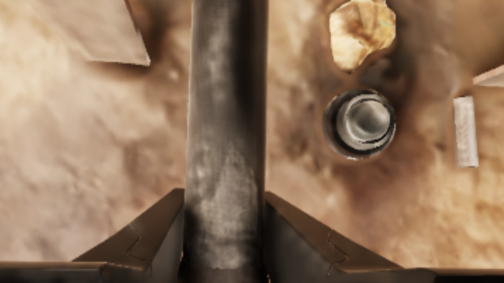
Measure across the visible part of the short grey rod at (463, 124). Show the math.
Real span: about 4.4 cm
Edge pixels: (461, 95), (467, 167)
Span in the image = sqrt((467 - 461)^2 + (167 - 95)^2) = 72 px
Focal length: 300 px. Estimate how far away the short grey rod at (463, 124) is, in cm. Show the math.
Depth = focal length * real span / span in the image = 300 * 4.4 / 72 = 18.3 cm
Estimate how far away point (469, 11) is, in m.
0.198
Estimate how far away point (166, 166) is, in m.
0.182
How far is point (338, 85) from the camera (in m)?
0.185
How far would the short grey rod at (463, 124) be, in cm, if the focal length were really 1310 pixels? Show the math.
Depth = focal length * real span / span in the image = 1310 * 4.4 / 72 = 80.1 cm
